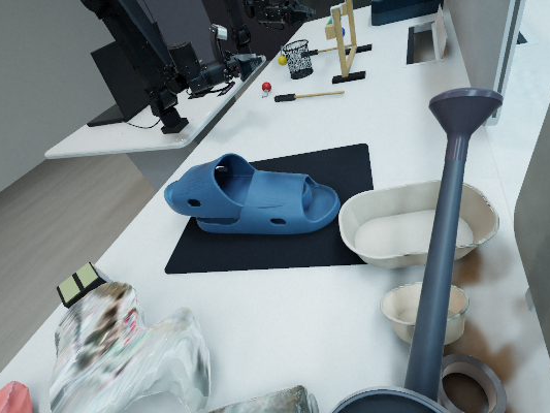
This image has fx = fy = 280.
Prompt: distance camera the green crossbar at pixel (344, 9)
A. 191 centimeters B. 401 centimeters C. 91 centimeters D. 842 centimeters
Response: C.

Prompt: How far away from the viewer does the trestle at pixel (354, 76) sit?
A. 40 centimeters B. 82 centimeters C. 165 centimeters
Response: B.

Prompt: Work out how far the spot at pixel (162, 144) is from the camera's viewpoint.
A. 142 centimeters B. 94 centimeters
Response: B.

